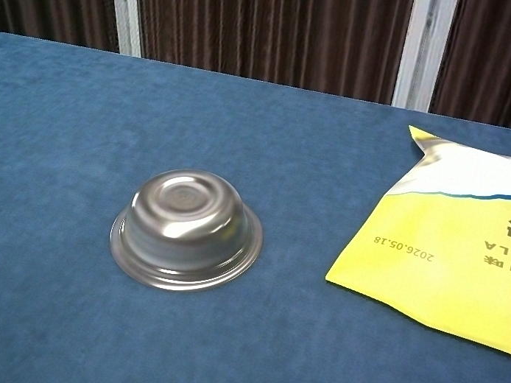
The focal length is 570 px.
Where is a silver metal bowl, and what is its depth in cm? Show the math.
Location: (170, 253)
Endpoints: (134, 278), (236, 192)
Apparent span = sqrt((236 - 134)^2 + (278 - 192)^2) = 133 px
Real span ≈ 11.4 cm
Depth = focal length * real span / apparent span = 570 * 11.4 / 133 = 48.9 cm
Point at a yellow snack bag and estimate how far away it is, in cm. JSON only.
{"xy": [500, 264], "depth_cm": 43.5}
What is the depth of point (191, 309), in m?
0.449
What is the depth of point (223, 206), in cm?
47.9
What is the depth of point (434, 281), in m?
0.438
